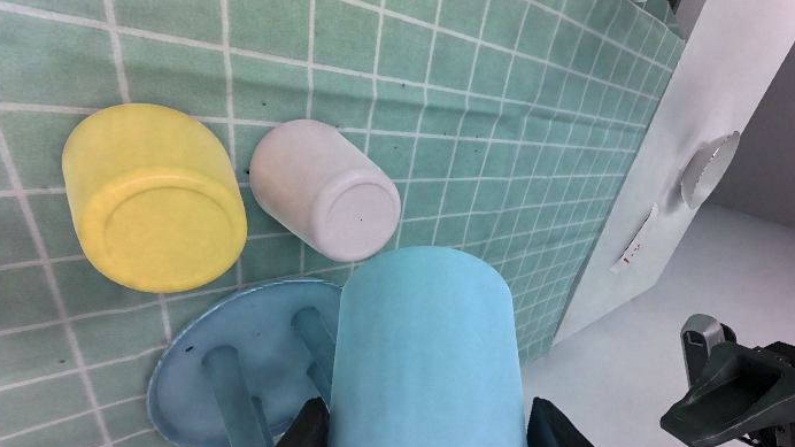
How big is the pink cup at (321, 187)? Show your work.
Real size ≈ 10.1 cm
Edge pixels: (263, 138), (386, 243)
Size in pixels = √((386 - 263)² + (243 - 138)²) = 162 px
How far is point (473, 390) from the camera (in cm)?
9.4
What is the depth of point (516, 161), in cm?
37.8
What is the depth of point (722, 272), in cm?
152.0
